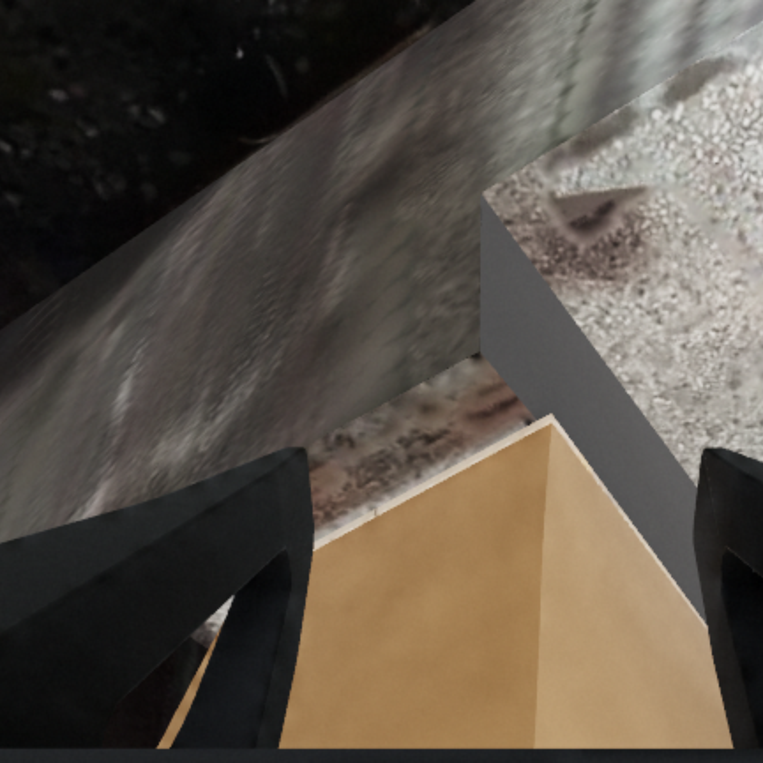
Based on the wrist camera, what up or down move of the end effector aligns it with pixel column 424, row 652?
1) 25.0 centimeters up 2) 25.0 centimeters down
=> 2) 25.0 centimeters down
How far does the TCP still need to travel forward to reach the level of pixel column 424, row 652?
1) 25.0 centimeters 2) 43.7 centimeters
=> 1) 25.0 centimeters
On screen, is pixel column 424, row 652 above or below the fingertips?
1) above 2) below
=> 2) below
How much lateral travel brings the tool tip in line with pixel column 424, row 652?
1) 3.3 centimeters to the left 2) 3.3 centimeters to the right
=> 1) 3.3 centimeters to the left
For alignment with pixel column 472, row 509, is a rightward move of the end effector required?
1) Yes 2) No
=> 2) No
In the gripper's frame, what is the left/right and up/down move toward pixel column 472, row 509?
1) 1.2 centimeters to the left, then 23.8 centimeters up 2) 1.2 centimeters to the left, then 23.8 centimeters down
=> 2) 1.2 centimeters to the left, then 23.8 centimeters down
